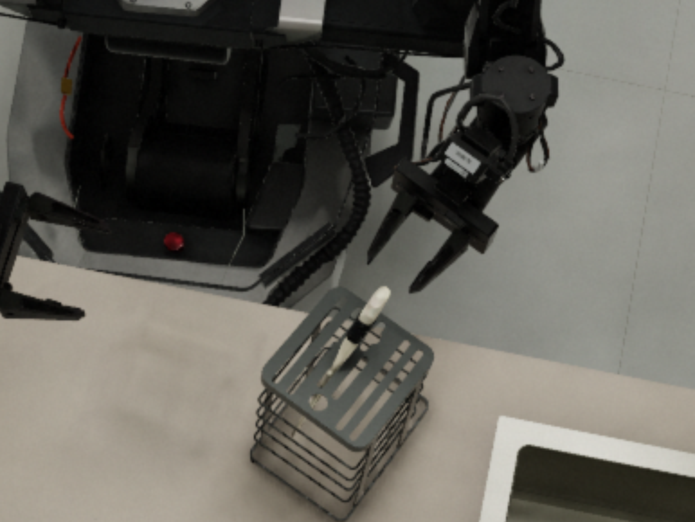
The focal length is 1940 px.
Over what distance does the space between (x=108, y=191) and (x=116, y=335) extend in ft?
2.481

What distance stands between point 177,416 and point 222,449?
56 millimetres

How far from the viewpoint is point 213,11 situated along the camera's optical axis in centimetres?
215.4

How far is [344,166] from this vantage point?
2.619 meters

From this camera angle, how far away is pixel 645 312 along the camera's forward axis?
2.825 m

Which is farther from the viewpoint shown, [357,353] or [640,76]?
[640,76]

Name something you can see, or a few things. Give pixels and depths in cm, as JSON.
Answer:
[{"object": "dark gray rack", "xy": [305, 391], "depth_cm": 171.9}, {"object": "white knife", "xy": [375, 308], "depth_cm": 167.6}]

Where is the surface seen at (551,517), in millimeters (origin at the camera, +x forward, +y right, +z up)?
(2101, 222, -280)

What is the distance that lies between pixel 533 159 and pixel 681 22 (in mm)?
331

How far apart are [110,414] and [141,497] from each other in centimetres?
9.0

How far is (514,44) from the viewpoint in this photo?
5.795ft

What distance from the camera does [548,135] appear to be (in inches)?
114.78

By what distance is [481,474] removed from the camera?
192.1 cm

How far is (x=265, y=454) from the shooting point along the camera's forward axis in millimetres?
1922

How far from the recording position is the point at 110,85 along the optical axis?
2.748 m

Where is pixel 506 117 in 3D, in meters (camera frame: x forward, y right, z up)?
(1.689, 0.139, 0.124)
